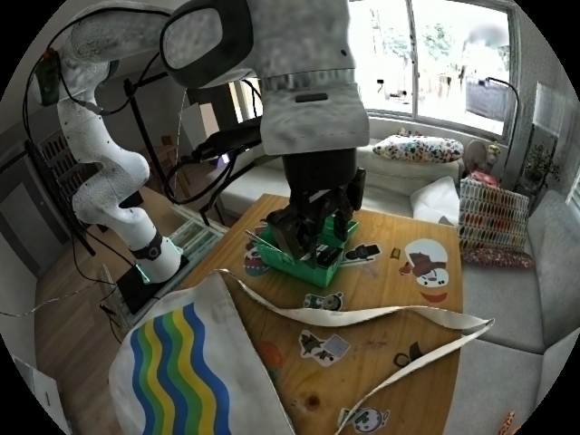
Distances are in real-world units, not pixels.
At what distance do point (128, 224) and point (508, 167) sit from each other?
7.746ft

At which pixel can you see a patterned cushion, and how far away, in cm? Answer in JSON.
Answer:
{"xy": [488, 218], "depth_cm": 78.0}

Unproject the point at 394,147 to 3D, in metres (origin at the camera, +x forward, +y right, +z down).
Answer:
(1.366, 0.753, -0.505)

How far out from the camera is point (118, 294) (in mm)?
606

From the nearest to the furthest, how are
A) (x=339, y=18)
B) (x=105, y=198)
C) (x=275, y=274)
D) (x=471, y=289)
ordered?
(x=339, y=18), (x=275, y=274), (x=105, y=198), (x=471, y=289)

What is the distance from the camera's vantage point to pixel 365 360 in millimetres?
232

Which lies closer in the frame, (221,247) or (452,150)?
(221,247)

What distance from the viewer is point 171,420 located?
17.3 centimetres

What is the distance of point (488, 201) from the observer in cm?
77.0

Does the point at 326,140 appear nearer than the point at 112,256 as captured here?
Yes

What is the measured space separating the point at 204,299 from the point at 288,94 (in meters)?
0.343

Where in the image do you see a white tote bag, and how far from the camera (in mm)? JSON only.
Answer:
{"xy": [199, 340], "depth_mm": 274}

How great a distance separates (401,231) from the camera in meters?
0.400

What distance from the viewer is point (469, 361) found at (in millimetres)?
483

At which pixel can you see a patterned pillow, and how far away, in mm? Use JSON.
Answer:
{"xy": [414, 144], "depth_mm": 1295}

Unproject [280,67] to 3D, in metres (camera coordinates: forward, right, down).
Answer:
(0.125, -0.007, -0.105)

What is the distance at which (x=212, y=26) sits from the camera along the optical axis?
0.339ft

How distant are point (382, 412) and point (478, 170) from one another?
1879 mm

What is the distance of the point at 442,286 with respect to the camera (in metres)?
0.285

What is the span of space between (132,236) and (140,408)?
446 mm

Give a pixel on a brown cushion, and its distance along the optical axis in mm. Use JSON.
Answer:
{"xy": [475, 163], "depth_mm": 1231}
